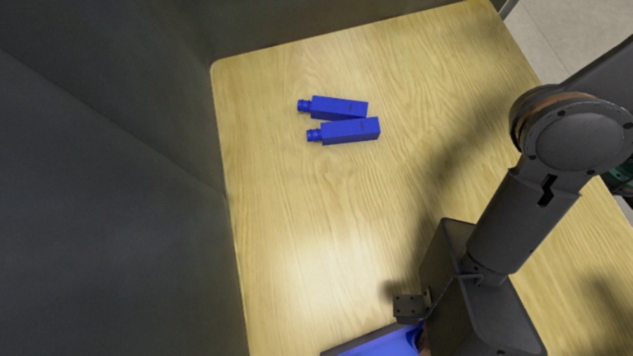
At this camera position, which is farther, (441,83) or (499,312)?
(441,83)

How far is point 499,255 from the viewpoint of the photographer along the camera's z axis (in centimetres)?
19.1

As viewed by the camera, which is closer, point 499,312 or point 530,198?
point 530,198

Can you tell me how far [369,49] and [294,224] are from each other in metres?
0.374

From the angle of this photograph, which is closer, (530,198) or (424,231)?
(530,198)

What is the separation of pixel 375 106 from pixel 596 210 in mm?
381

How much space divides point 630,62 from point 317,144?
34.1cm

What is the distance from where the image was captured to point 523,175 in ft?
0.564

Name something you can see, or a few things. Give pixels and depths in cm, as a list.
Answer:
- blue table leg (371,132): 40.0 cm

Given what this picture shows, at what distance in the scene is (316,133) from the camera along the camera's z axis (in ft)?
1.344

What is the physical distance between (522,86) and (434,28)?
7.91 inches

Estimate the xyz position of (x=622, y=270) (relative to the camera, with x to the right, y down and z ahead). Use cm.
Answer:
(44.4, 13.4, 34.9)

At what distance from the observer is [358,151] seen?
0.423 metres

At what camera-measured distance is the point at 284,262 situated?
1.234 ft

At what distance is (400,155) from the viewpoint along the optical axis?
417mm

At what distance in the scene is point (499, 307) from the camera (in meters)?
0.193

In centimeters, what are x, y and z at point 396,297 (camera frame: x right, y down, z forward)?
(9.5, 14.0, 28.4)

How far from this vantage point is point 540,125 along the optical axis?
0.156 m
